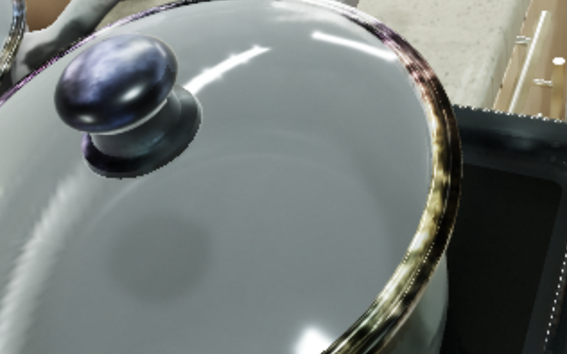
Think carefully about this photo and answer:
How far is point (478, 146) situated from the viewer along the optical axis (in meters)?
0.325

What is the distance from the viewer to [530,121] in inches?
12.48

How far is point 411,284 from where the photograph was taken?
17.4 centimetres

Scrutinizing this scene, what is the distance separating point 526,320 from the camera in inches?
10.69

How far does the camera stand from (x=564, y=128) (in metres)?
0.311
